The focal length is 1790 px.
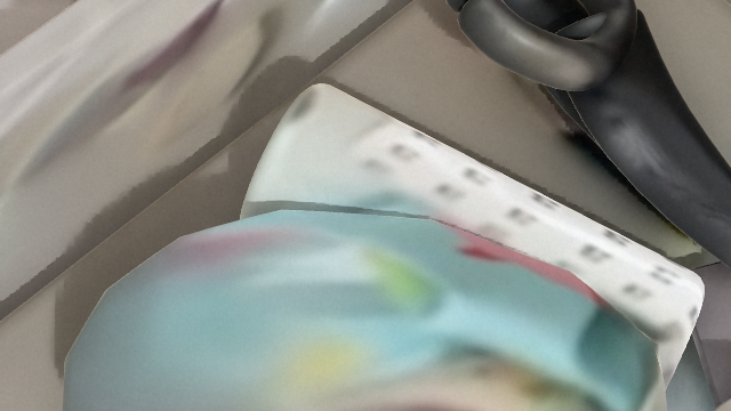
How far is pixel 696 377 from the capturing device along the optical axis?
17.82 inches

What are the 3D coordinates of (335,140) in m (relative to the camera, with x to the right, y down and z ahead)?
(-0.007, -0.016, 0.439)

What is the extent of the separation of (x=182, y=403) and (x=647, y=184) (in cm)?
13.7

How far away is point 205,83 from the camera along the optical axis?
492mm

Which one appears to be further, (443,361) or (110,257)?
(110,257)

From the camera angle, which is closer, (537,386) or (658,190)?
(537,386)

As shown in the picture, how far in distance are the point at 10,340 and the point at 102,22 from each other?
89 millimetres

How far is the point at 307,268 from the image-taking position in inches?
15.86

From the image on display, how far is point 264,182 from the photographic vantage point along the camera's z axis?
438 mm

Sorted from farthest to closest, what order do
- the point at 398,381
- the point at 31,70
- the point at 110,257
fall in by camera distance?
1. the point at 110,257
2. the point at 31,70
3. the point at 398,381

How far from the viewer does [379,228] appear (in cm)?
41.7

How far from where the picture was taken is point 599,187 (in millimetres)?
482

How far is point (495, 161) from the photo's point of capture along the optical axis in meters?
0.486

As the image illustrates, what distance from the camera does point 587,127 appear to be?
45.8 centimetres

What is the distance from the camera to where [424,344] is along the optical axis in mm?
394

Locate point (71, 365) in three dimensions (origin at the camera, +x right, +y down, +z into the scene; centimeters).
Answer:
(-6.7, 3.6, 40.6)

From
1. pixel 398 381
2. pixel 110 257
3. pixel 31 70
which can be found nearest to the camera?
pixel 398 381

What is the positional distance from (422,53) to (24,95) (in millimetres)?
119

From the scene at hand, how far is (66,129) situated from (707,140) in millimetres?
164

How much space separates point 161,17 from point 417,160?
0.076 m

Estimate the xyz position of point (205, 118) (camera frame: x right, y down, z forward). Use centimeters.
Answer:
(-4.5, -2.5, 50.4)

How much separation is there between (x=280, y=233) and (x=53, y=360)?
0.088 meters

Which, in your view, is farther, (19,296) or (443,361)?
(19,296)
